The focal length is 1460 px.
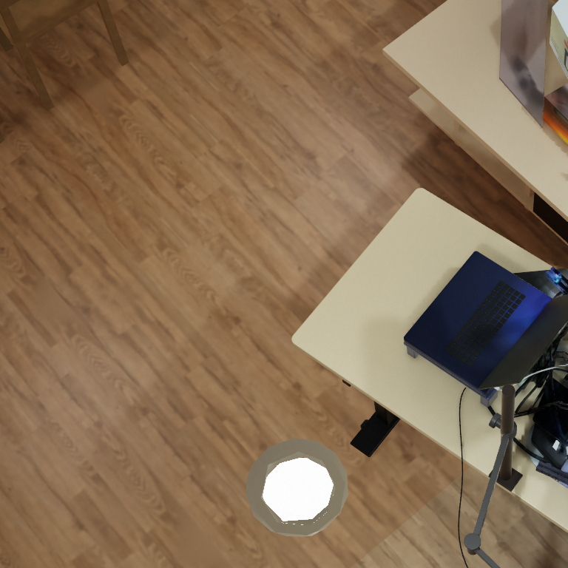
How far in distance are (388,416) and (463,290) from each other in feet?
2.596

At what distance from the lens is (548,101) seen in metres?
5.027

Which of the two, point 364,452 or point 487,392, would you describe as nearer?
point 487,392

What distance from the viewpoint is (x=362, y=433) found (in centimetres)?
509.5

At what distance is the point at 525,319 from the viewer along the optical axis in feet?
14.205

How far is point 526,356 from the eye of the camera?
410.8 centimetres

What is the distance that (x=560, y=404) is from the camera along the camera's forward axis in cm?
425.7

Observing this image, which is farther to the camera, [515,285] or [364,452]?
[364,452]

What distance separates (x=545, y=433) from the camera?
424.0 centimetres

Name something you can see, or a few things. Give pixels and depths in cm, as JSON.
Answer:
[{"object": "laptop stand", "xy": [484, 401], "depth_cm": 429.9}]

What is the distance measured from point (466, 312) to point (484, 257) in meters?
0.194

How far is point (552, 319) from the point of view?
4.178 metres

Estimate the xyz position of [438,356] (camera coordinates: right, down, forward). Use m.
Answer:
(0.456, 0.214, 4.309)

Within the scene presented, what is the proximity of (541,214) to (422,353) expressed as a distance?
1.225m

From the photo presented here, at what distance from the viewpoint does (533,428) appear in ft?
13.956

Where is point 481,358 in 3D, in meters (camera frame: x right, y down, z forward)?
(0.578, 0.218, 4.291)

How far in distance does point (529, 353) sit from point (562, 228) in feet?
4.153
